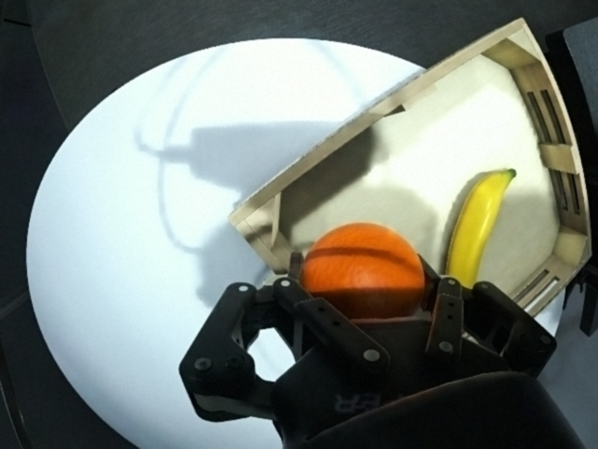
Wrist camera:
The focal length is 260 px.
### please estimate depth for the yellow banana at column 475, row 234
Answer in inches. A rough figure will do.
About 7 inches.

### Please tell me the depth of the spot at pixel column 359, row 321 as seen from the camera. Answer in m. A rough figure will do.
About 0.10 metres.

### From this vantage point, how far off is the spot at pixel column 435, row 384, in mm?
About 61 millimetres.

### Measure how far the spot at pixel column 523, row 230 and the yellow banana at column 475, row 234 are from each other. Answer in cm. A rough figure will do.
About 11 centimetres.

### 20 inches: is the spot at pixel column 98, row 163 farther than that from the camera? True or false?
False.

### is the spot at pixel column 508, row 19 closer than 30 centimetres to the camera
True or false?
False.

